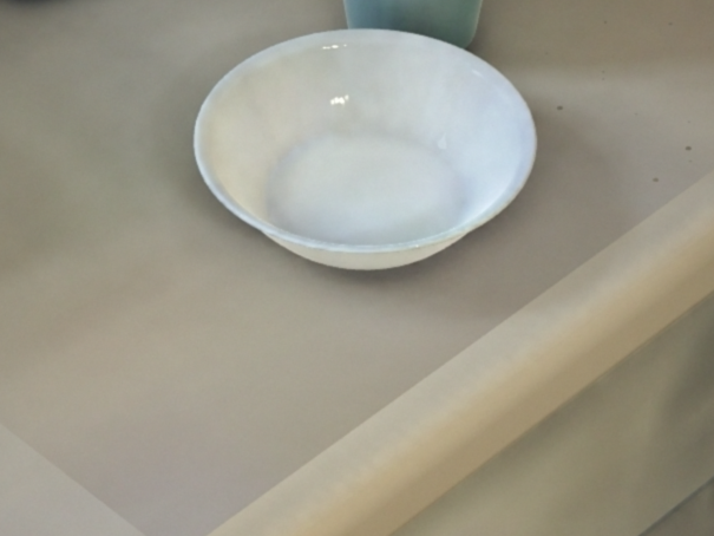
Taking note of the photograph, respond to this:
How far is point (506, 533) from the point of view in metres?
1.29

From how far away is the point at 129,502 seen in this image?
1155 mm

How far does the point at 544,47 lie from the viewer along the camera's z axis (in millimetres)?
1351

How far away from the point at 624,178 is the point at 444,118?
0.257 ft

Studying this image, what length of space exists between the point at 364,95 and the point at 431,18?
0.149 feet

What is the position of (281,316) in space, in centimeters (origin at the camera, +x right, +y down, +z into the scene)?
(-3.0, 1.9, 122.8)

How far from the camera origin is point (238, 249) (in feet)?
4.12

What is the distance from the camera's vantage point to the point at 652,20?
1365mm

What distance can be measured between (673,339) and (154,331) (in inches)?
9.09

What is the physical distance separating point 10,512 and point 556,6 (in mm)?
369

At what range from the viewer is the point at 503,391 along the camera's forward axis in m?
1.21

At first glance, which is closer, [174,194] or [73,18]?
[174,194]

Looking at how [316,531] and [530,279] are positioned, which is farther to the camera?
[530,279]

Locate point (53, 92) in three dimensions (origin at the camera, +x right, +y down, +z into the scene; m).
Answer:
(-0.128, -0.074, 1.327)

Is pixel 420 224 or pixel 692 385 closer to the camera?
pixel 420 224

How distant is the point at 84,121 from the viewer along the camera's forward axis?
1.31 metres

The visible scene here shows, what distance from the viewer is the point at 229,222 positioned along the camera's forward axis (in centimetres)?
126.8

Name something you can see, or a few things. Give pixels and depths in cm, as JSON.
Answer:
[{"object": "white bowl", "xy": [440, 141], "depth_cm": 129.4}]
